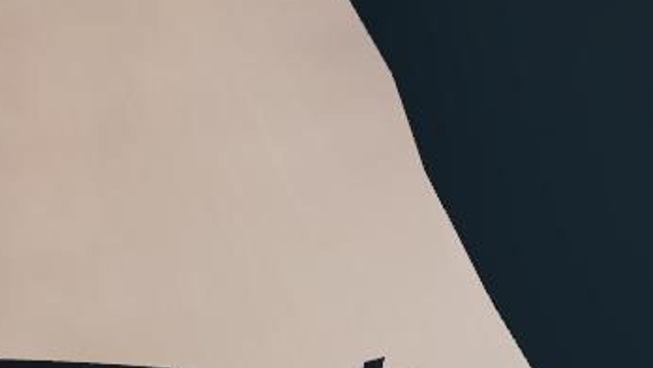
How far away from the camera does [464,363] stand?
0.674 metres

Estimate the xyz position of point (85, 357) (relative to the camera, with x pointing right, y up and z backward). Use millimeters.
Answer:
(-126, -90, -645)

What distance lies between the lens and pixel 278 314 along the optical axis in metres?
0.682

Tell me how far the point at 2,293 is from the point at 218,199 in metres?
0.140

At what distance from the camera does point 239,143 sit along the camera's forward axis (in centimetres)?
77.3

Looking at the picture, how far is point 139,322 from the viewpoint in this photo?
0.666 m

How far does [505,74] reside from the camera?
3.127ft

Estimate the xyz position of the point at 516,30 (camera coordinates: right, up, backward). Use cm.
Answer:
(14.9, 11.9, -99.1)

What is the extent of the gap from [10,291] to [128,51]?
0.705 feet

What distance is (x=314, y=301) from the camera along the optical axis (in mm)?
691

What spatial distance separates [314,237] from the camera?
0.725 meters

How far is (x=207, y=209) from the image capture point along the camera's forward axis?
731 millimetres

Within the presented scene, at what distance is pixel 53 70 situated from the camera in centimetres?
80.1

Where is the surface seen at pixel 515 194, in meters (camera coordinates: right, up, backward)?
(0.129, -0.007, -0.865)
